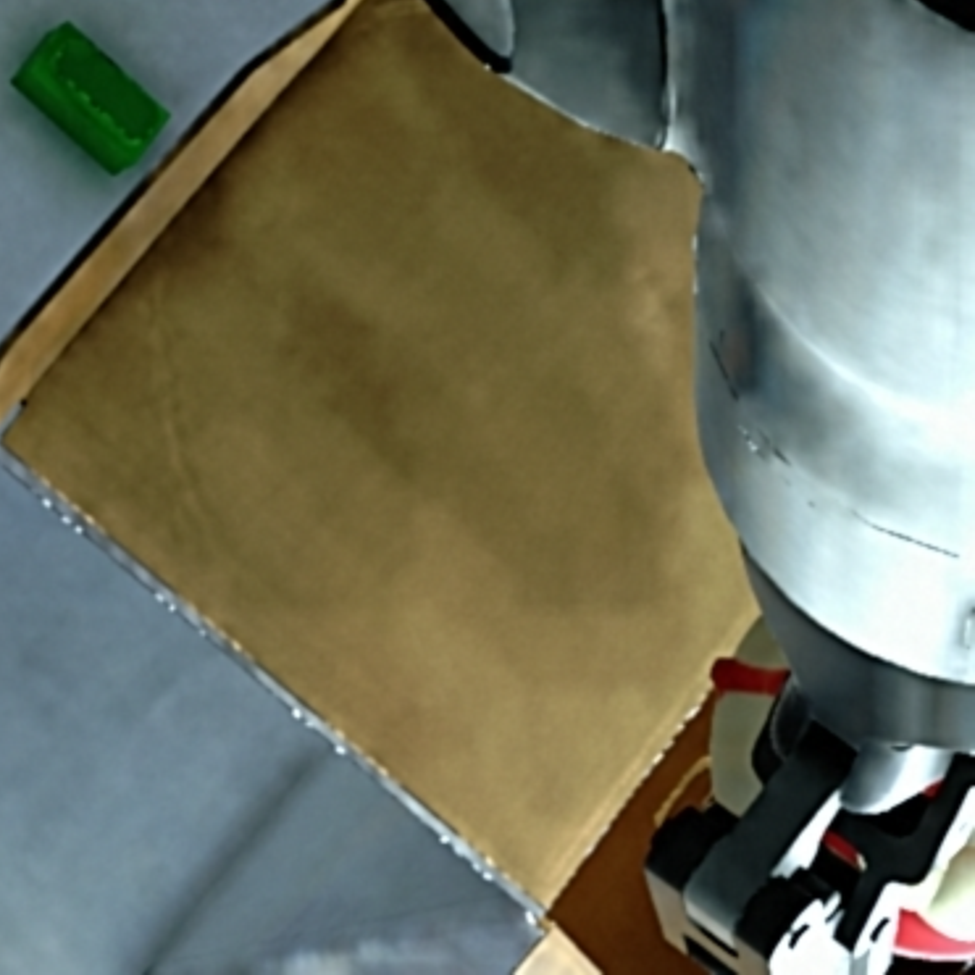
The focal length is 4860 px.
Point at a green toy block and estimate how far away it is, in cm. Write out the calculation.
Position in the image: (127, 116)
Opposite edges: (34, 47), (146, 149)
Size in pixels = √((146 - 34)² + (149 - 47)²) = 151 px
Physical size ≈ 3.3 cm
Distance = focal length × physical size / size in pixels = 4860 × 3.3 / 151 = 106.2 cm
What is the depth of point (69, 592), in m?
1.036
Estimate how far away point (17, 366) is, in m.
0.877
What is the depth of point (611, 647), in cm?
89.7
